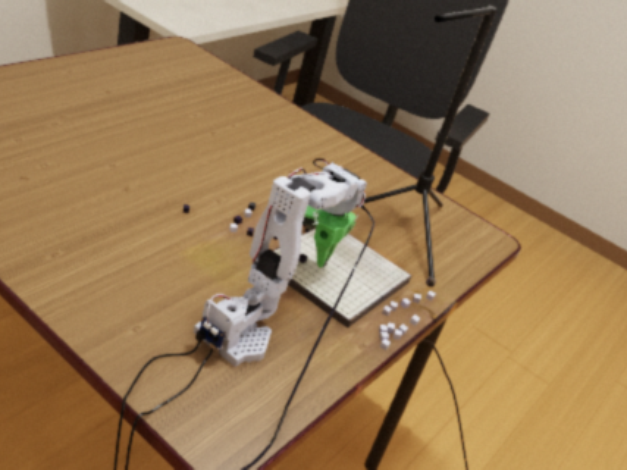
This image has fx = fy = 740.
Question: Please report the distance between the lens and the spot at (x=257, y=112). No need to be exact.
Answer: 5 feet

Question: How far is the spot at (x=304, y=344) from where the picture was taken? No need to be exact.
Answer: 4 feet

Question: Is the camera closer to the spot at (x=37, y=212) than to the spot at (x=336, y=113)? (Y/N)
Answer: Y

